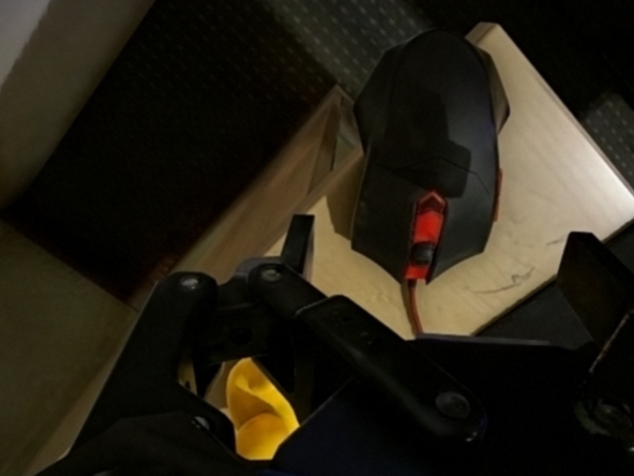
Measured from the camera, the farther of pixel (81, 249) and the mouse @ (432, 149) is pixel (81, 249).
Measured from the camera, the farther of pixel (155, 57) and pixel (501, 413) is pixel (155, 57).
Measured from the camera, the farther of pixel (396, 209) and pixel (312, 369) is pixel (396, 209).
